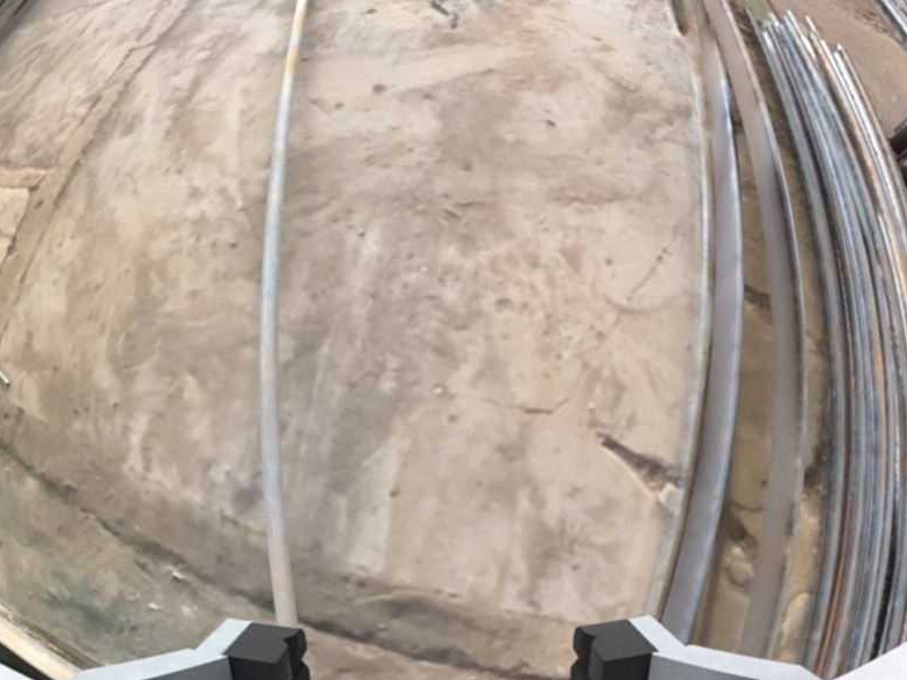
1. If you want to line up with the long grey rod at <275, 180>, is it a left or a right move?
Left, as far as I can tell.
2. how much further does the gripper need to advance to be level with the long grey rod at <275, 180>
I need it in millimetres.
199 millimetres along the approach axis.
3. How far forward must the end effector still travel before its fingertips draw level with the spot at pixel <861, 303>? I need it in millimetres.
About 200 millimetres.
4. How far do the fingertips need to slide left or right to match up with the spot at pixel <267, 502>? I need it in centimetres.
It's 9.1 centimetres left.
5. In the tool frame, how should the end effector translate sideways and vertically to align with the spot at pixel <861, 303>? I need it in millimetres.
It's 360 millimetres right and 131 millimetres up in the gripper's frame.
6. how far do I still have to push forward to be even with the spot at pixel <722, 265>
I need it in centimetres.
It's 20.2 centimetres.
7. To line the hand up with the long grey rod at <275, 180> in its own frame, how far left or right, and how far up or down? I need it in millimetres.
It's 112 millimetres left and 203 millimetres up.
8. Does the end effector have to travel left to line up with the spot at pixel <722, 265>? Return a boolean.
false
